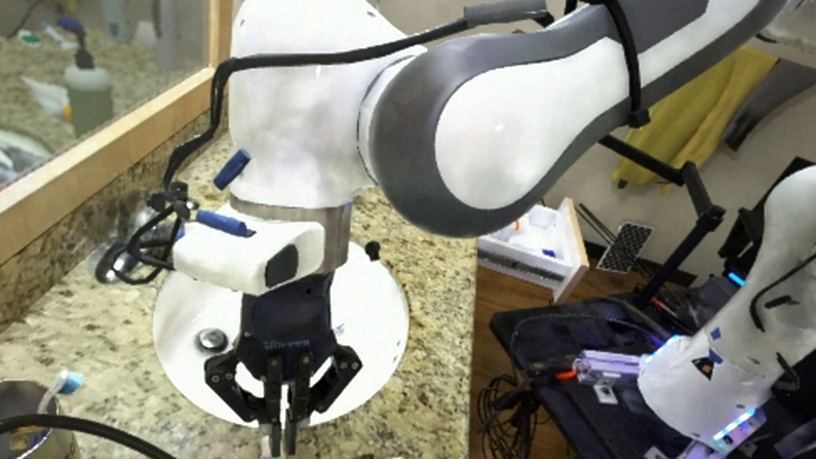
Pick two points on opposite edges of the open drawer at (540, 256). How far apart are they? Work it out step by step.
Real span ≈ 20.6 cm
Edge pixels: (492, 269), (583, 245)
Span in the image = √((583 - 492)² + (269 - 245)²) = 94 px
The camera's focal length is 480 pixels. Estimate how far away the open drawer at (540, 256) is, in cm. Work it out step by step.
Distance = focal length × real span / span in the image = 480 × 20.6 / 94 = 105.2 cm
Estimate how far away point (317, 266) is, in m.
0.322
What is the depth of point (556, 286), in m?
1.097
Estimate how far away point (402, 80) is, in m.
0.230
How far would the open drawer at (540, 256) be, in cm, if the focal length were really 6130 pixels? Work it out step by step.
Distance = focal length × real span / span in the image = 6130 × 20.6 / 94 = 1343.4 cm
